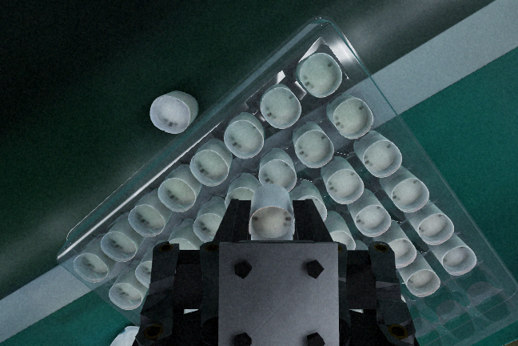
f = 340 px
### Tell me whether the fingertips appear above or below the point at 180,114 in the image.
In the image, the fingertips are below the point at 180,114.

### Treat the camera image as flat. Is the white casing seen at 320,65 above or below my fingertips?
In the camera image, the white casing seen at 320,65 is above the fingertips.

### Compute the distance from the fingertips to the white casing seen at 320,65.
The Euclidean distance from the gripper fingertips to the white casing seen at 320,65 is 11.8 centimeters.

